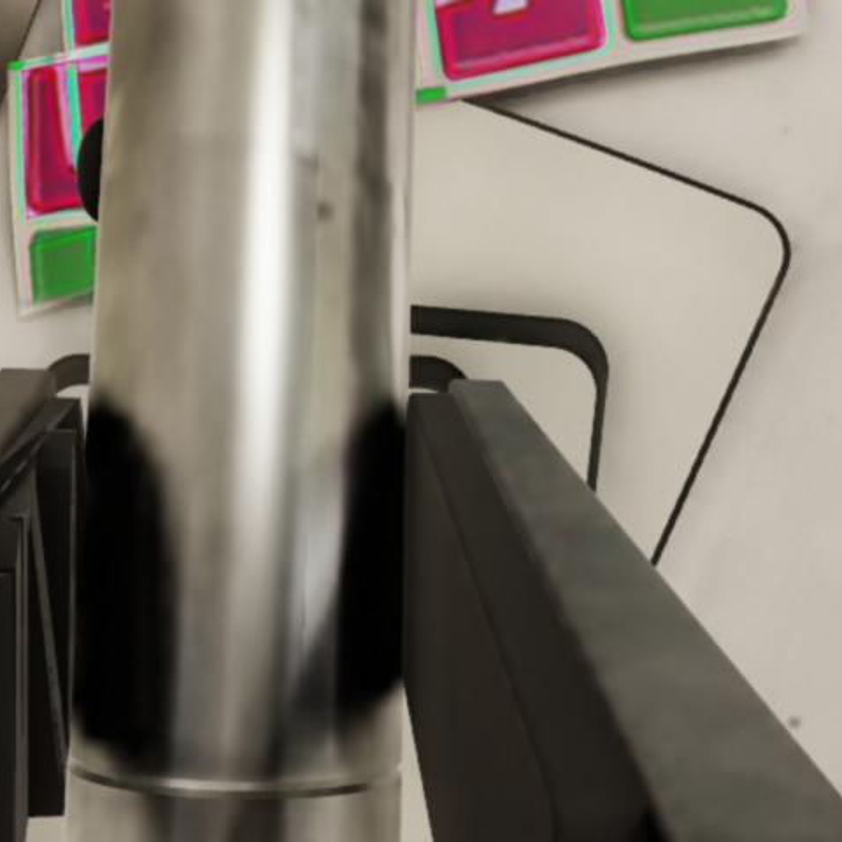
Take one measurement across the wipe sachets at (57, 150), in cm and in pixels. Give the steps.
Actual size ≈ 4.4 cm
Edges: (57, 52), (57, 304)
Size in the image = 304 - 52 = 252 px
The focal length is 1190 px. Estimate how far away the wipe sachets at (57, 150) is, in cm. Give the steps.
Distance from the camera = focal length * actual size / size in the image = 1190 * 4.4 / 252 = 20.8 cm
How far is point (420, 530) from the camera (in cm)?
7.4
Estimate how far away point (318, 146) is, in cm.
7.8
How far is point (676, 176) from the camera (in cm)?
17.9
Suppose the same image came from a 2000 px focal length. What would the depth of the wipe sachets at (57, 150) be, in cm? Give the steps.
Distance from the camera = focal length * actual size / size in the image = 2000 * 4.4 / 252 = 34.9 cm
